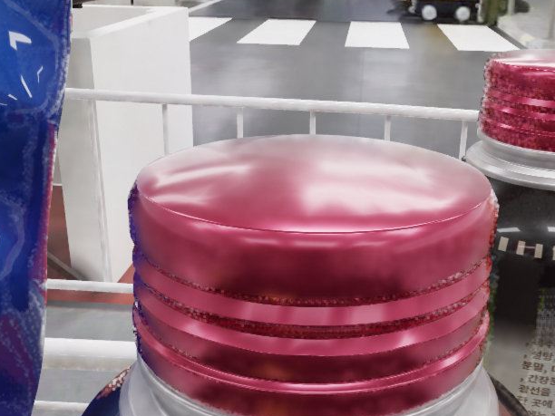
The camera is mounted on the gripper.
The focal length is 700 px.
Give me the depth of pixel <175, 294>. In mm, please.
It's about 63mm away.
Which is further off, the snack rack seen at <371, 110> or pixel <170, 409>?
It would be the snack rack seen at <371, 110>.
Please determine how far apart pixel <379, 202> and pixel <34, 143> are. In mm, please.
88mm or so.
